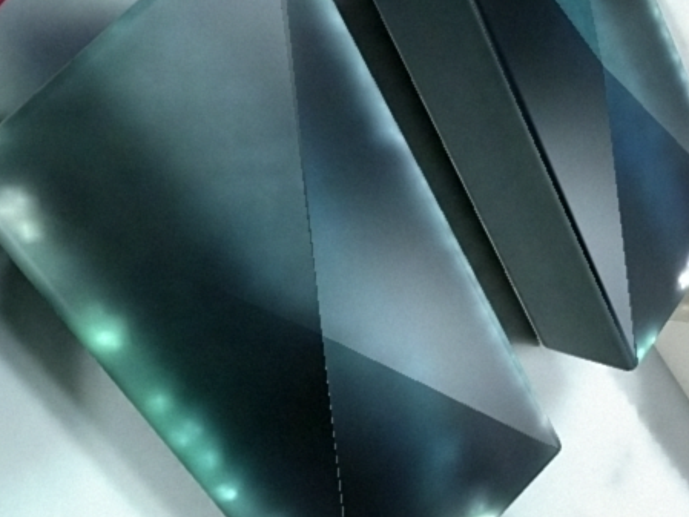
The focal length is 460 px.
What distance separates the point at 45,382 from the camera, in centimetres?
Answer: 18.4
How do the point at 178,80 and the large black box seen at 583,215 compare, which is closer to the camera?
Answer: point at 178,80
How far away from the viewer does the point at 445,283 sit, in centimetres?
Answer: 16.6
Let me check the distance from the point at 194,263 to the large black box seen at 583,215. Use centimetres.
Answer: 15.2
From the point at 178,80, how far is the point at 445,283, in centimetres?
Answer: 10.6
Given 21 cm, is the point at 424,402 nearer the camera than that? (yes/no)
Answer: Yes
how much behind the point at 194,263 is the point at 467,31
Use centimetres.
Answer: 3.4
Would you say the point at 187,131 sits under 20 cm away from the camera? (yes/no)
Answer: Yes
